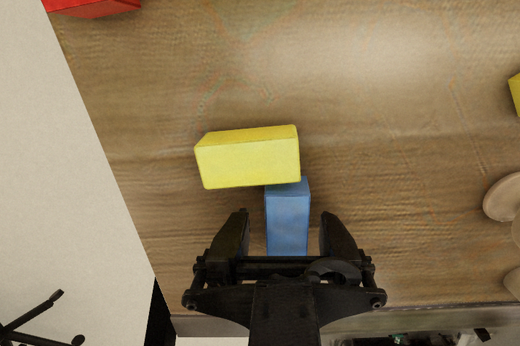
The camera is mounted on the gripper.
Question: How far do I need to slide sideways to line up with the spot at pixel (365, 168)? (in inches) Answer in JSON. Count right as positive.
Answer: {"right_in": 2.3}

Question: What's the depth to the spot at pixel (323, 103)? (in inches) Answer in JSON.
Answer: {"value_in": 6.6}

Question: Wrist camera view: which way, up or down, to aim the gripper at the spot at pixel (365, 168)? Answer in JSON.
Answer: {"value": "up"}

